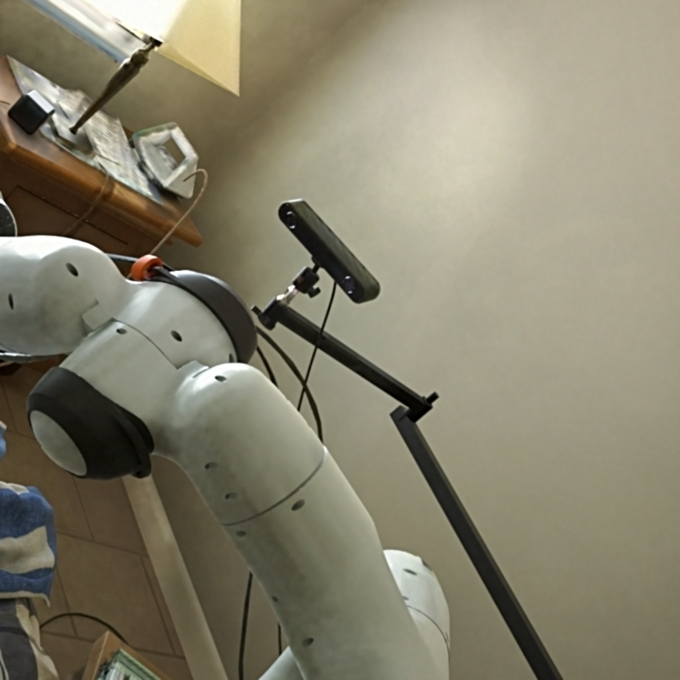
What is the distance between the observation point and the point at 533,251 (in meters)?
2.63

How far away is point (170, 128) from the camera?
301.1 cm

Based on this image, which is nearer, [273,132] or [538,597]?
[538,597]

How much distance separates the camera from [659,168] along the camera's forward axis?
250.8 centimetres

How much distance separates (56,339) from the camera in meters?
1.02

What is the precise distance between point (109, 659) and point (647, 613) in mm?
1181

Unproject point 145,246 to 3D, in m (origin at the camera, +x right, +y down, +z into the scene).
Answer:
(-0.476, -0.228, 2.904)

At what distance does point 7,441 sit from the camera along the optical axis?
290.5cm

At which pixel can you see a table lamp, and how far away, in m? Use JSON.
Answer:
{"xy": [213, 24], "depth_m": 2.580}

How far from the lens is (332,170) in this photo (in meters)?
3.10

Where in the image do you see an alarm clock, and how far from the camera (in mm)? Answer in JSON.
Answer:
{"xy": [29, 120], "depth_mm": 2576}

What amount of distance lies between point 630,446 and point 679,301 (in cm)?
30.8

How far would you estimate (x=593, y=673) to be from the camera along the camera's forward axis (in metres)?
2.23

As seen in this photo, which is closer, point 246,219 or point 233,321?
point 233,321

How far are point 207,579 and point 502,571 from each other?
0.82 meters

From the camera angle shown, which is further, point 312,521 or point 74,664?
point 74,664

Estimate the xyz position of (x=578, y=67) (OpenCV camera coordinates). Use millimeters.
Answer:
(547, -625, 2726)

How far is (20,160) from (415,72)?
104.9 cm

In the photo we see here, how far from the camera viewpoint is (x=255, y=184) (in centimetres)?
327.0
